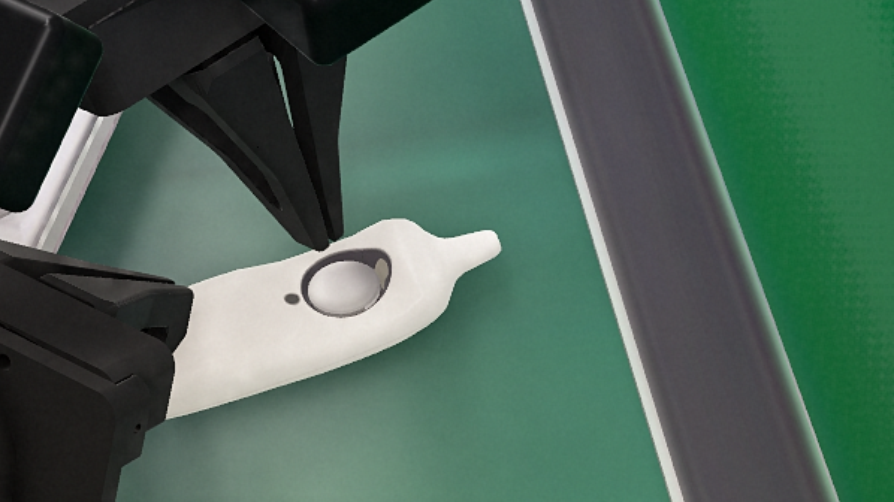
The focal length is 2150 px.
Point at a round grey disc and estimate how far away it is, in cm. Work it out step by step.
Location: (343, 280)
Edges: (307, 289), (379, 289)
Size in pixels = 379 - 307 = 72 px
True size ≈ 2.0 cm
Depth = focal length * true size / size in pixels = 2150 * 2.0 / 72 = 59.7 cm
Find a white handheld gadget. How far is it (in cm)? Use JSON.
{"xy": [281, 333], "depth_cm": 57.9}
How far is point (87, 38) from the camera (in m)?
0.452
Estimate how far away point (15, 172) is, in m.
0.446
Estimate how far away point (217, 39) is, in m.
0.516
